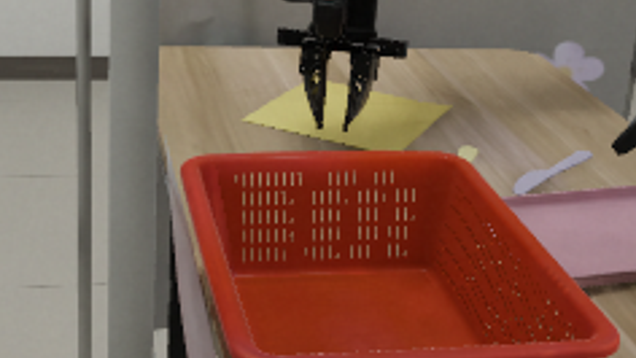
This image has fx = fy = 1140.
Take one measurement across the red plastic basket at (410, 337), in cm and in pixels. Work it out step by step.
Real size ≈ 25.8 cm
Edges: (215, 309), (576, 284)
Size in the image = √((576 − 215)² + (309 − 284)²) = 362 px
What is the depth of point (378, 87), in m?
1.528
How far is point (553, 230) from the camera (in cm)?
113.0
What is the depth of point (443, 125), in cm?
140.7
